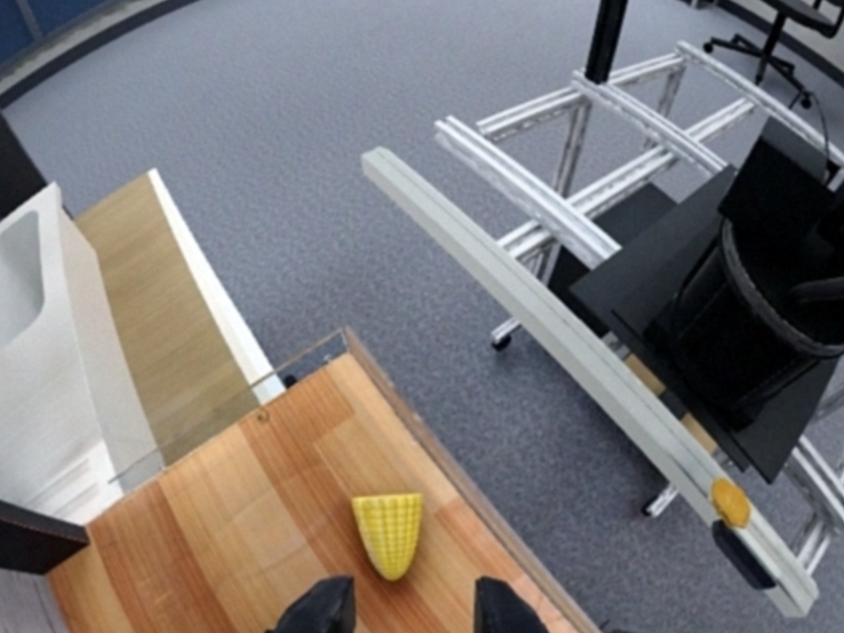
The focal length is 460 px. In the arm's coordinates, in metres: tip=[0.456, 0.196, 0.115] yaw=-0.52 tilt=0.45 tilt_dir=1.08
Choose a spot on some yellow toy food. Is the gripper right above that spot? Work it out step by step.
Yellow toy food: pixel (388, 555)
Going straight down, the gripper lands at: (417, 595)
Offset right in the picture ~ -0.012 m
Offset up in the picture ~ 0.019 m
Picture right, in the arm's axes = (cos(yaw), sin(yaw)) = (cos(-0.52), sin(-0.52)) = (0.868, -0.497)
Picture up, in the arm's axes = (-sin(yaw), cos(yaw)) = (0.497, 0.868)
Move = offset right * picture right + offset up * picture up = -0.012 * (0.868, -0.497) + 0.019 * (0.497, 0.868) = (-0.001, 0.022) m
Goal = tip + move = (0.456, 0.196) + (-0.001, 0.022) = (0.455, 0.218) m
Distance to move = sqrt((-0.001)**2 + 0.022**2) = 0.022 m
Lined up (within 0.02 m)? 0.022 >= 0.02, so no
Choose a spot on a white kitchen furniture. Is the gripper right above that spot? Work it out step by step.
White kitchen furniture: pixel (194, 260)
Going straight down, the gripper lands at: (417, 595)
Offset right in the picture ~ -0.244 m
Offset up in the picture ~ 0.301 m
Picture right, in the arm's axes = (cos(yaw), sin(yaw)) = (cos(-0.52), sin(-0.52)) = (0.868, -0.497)
Picture up, in the arm's axes = (-sin(yaw), cos(yaw)) = (0.497, 0.868)
Move = offset right * picture right + offset up * picture up = -0.244 * (0.868, -0.497) + 0.301 * (0.497, 0.868) = (-0.062, 0.383) m
Goal = tip + move = (0.456, 0.196) + (-0.062, 0.383) = (0.394, 0.579) m
Distance to move = sqrt((-0.062)**2 + 0.383**2) = 0.388 m
Lined up (within 0.02 m)? 0.388 >= 0.02, so no
